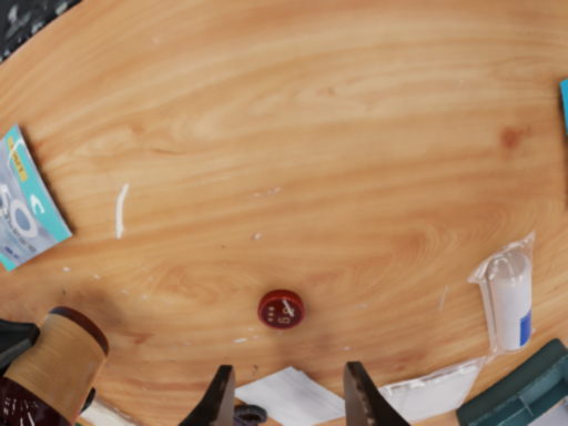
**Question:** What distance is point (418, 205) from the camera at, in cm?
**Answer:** 13.5

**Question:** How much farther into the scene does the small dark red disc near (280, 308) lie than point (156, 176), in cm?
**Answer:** 2.2

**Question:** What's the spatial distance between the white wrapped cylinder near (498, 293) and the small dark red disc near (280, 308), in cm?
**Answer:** 12.8

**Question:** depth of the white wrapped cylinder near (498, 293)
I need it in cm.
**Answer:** 13.4

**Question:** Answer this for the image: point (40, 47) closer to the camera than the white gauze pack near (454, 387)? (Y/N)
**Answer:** Y

